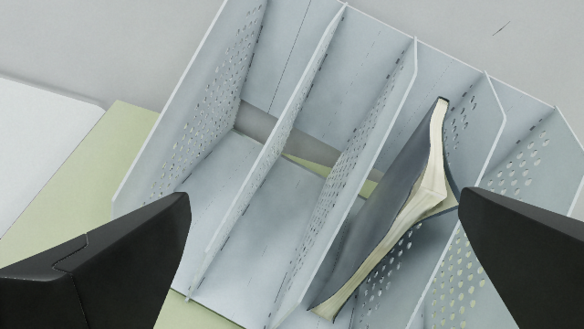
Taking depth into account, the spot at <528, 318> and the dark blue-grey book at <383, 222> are 8.1 in apart.
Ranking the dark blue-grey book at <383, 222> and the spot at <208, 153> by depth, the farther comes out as the spot at <208, 153>.
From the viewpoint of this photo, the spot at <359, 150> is 14.4 in away.
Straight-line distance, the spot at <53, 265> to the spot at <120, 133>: 17.1 in.
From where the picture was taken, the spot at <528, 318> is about 3.3 in away.
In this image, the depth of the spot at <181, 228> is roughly 4.0 in.
